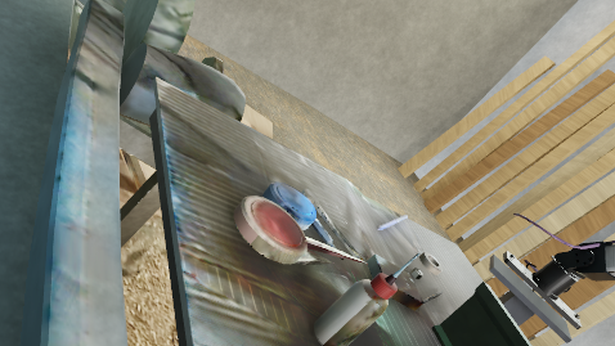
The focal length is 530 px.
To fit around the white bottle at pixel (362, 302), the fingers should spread 3.8 cm.
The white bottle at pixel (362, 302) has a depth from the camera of 50.1 cm.
